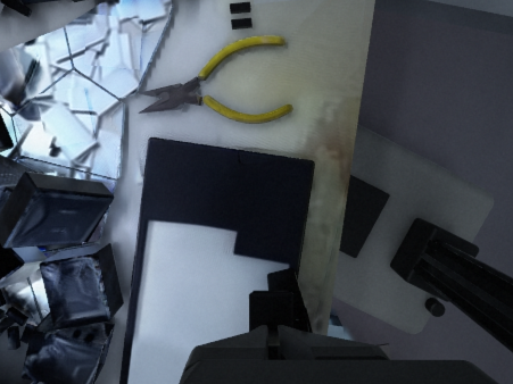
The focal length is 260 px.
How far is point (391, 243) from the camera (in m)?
0.724
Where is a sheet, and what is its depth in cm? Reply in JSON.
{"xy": [146, 5], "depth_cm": 20.0}
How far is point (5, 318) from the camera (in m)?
0.221
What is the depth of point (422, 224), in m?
0.679
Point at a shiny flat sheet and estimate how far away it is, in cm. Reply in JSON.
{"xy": [110, 34], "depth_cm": 19.9}
